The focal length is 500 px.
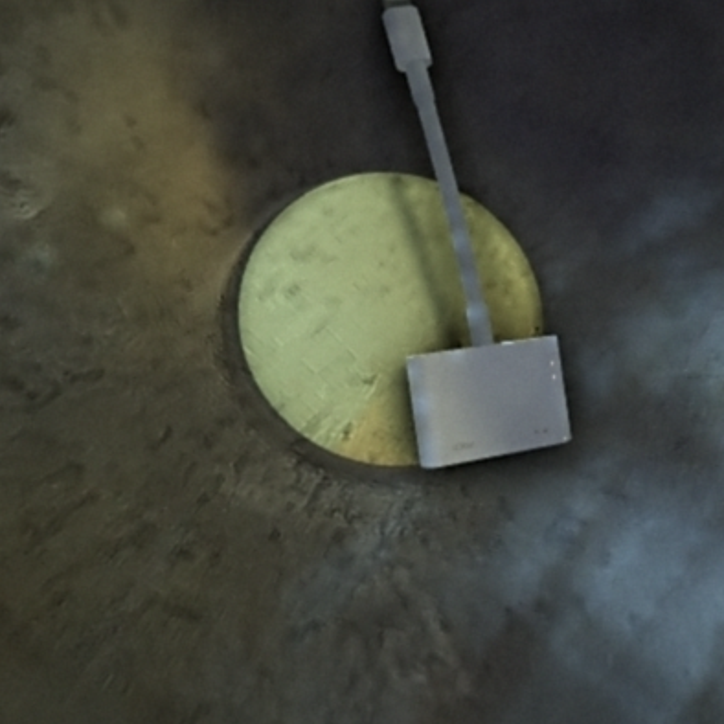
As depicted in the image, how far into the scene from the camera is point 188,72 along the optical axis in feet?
0.387

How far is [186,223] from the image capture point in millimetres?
126

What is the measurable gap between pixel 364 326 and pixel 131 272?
0.050 metres

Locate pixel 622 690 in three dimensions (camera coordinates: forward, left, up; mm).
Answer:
(84, -47, -57)

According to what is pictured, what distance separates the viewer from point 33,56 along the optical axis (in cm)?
10.2

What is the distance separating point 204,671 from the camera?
0.302ft

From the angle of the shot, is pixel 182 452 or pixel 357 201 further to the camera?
pixel 357 201

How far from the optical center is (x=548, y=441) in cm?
11.5

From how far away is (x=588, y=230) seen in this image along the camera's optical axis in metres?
0.131

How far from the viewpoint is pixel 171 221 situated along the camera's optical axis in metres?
0.124

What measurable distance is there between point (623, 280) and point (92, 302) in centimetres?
12.4

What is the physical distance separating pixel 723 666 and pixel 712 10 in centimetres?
13.6

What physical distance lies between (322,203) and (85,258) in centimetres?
5.2

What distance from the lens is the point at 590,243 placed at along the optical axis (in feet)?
0.429

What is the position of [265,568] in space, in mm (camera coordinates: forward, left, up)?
(108, 15, -38)

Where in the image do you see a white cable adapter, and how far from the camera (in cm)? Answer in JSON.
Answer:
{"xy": [471, 386], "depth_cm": 11.6}
